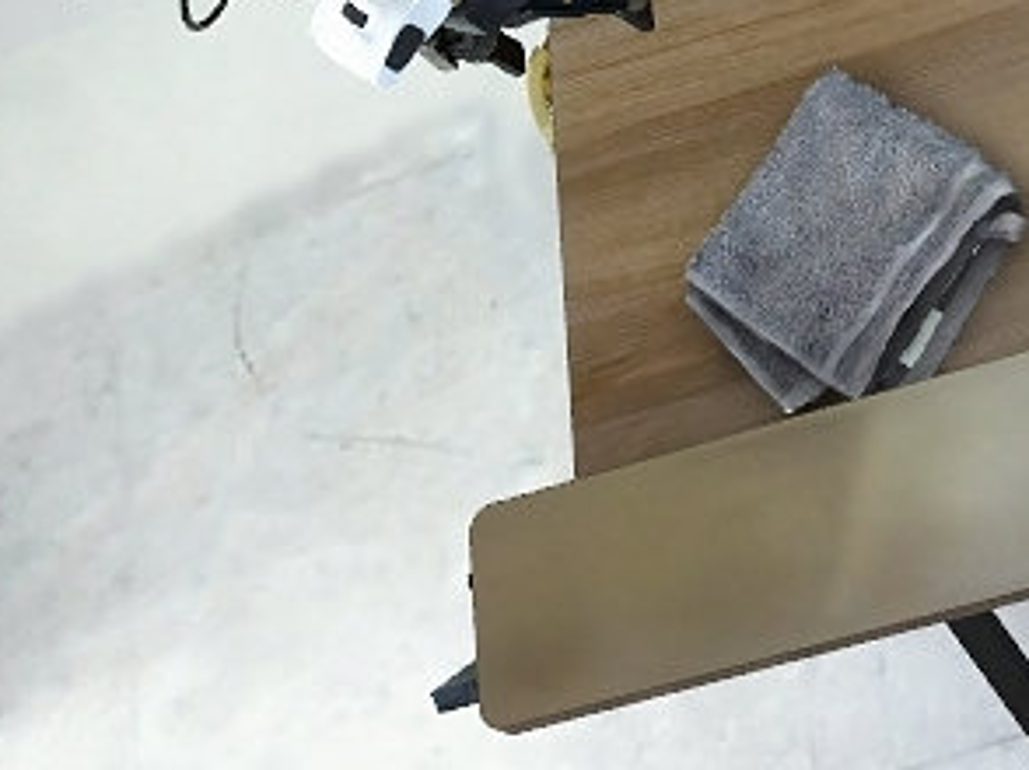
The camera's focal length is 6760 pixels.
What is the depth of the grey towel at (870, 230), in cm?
430.6
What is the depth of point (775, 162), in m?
4.312
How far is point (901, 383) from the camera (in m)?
4.222
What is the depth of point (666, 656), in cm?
410.5
